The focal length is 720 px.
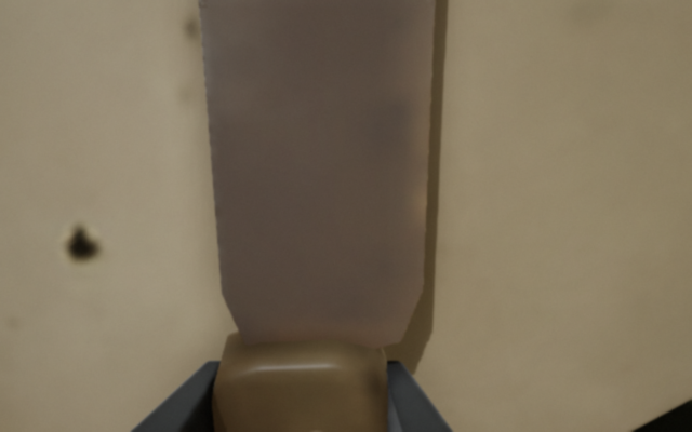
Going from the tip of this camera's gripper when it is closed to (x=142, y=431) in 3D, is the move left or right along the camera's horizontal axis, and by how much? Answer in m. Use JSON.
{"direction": "left", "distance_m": 0.021}

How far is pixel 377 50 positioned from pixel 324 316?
4.6cm

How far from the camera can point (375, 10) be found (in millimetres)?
98

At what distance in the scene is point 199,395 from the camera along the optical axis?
4.50 inches

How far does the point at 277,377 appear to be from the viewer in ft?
0.387

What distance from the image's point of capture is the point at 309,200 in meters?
0.111

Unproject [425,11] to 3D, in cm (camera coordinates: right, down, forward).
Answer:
(1.1, -2.8, 9.7)

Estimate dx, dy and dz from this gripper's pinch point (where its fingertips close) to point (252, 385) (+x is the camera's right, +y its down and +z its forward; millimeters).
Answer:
(-8, -5, -18)

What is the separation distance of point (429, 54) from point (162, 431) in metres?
0.065

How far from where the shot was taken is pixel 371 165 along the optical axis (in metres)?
0.108

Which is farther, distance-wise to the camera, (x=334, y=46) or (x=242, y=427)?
(x=242, y=427)

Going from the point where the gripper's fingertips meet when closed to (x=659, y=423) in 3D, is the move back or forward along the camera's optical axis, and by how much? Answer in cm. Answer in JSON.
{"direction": "forward", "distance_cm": 26.8}

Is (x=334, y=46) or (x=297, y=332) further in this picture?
(x=297, y=332)

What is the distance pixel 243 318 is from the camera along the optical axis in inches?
4.76

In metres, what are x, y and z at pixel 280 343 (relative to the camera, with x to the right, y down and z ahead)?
(-0.011, 0.022, 0.122)

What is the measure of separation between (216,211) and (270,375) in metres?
0.029

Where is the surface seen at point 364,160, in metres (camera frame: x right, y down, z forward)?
(0.003, -0.008, 0.108)

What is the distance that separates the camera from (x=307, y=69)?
10.1 cm

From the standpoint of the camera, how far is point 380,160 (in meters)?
0.107

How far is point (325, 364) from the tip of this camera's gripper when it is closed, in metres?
0.021

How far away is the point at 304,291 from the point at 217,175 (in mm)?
24

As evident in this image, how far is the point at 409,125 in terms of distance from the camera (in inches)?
4.13

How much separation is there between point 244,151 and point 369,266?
0.090 feet
